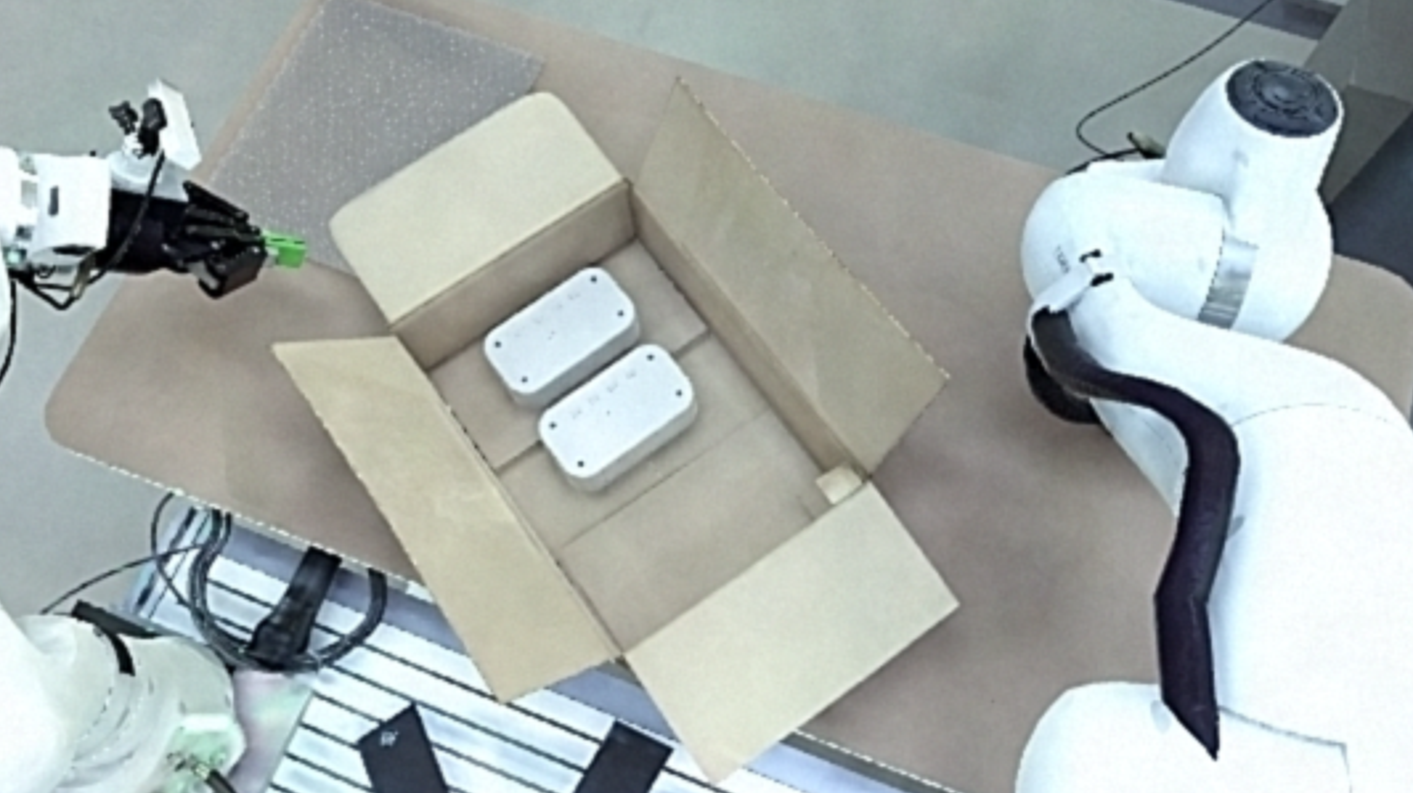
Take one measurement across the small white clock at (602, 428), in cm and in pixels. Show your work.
True size ~ 13.7 cm
Opposite edges: (557, 461), (683, 371)
Size in the image = sqrt((683 - 557)**2 + (461 - 371)**2) = 155 px
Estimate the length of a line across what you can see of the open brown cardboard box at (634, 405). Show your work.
True size ~ 58.6 cm
Opposite edges: (456, 138), (832, 702)
Size in the image = sqrt((832 - 456)**2 + (702 - 138)**2) = 678 px
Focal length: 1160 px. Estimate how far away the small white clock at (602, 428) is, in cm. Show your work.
Depth = focal length * true size / size in the image = 1160 * 13.7 / 155 = 102.5 cm
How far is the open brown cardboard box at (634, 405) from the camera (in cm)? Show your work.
Depth = focal length * true size / size in the image = 1160 * 58.6 / 678 = 100.3 cm
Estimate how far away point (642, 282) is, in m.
1.114
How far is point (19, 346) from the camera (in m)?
2.111
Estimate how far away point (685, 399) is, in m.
1.022
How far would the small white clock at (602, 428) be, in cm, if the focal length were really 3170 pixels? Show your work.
Depth = focal length * true size / size in the image = 3170 * 13.7 / 155 = 280.2 cm
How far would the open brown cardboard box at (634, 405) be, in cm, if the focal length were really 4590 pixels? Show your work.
Depth = focal length * true size / size in the image = 4590 * 58.6 / 678 = 396.7 cm
